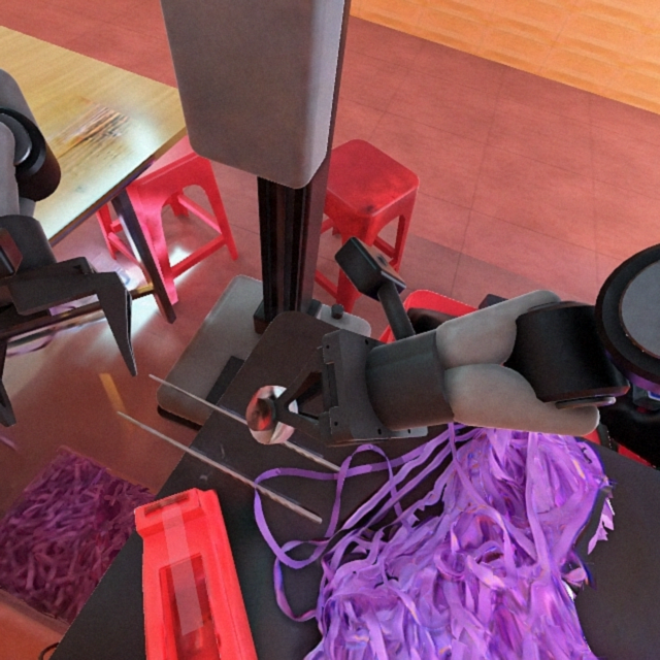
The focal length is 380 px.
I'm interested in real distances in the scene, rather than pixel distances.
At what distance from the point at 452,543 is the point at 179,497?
22.2 centimetres

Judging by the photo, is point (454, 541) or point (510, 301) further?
point (454, 541)

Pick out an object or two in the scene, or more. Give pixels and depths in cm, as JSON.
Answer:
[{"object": "thin rod", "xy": [235, 415], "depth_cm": 39.2}]

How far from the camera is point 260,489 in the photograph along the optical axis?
0.354 meters

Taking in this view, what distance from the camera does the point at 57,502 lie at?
852mm

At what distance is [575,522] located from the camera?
31.3 centimetres

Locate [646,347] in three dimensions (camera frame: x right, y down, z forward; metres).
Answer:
(0.129, 0.007, 0.155)

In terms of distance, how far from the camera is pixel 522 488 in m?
0.340

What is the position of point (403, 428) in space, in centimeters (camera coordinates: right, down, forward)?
(4.6, 6.2, 23.6)

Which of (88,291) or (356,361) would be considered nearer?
(356,361)

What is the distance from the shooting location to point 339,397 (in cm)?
21.5

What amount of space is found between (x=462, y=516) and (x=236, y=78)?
477mm

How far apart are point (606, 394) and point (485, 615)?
206 mm

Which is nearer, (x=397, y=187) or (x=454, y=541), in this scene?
(x=454, y=541)

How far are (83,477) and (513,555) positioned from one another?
959 mm

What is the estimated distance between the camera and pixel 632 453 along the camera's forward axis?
2.417ft

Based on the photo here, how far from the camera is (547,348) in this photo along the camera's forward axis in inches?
7.92

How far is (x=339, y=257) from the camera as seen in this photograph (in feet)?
0.902
